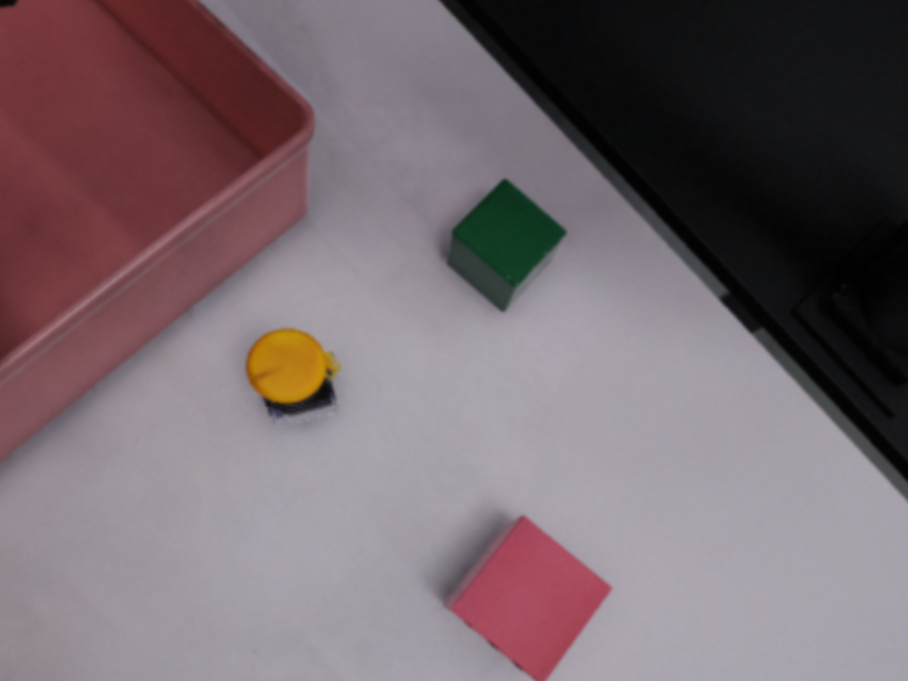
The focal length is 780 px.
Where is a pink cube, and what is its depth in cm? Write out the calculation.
Location: (529, 605)
Opposite edges: (479, 557), (577, 636)
Apparent size = sqrt((577 - 479)**2 + (636 - 557)**2) = 126 px
Physical size ~ 7.0 cm
Distance = focal length * physical size / apparent size = 780 * 7.0 / 126 = 43.3 cm
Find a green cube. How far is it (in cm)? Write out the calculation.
Location: (494, 240)
Opposite edges: (468, 282), (538, 206)
Apparent size = sqrt((538 - 468)**2 + (282 - 206)**2) = 103 px
Physical size ~ 6.4 cm
Distance = focal length * physical size / apparent size = 780 * 6.4 / 103 = 48.5 cm
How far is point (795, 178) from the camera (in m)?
0.563
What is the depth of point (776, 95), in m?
0.576
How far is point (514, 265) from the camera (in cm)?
44.5
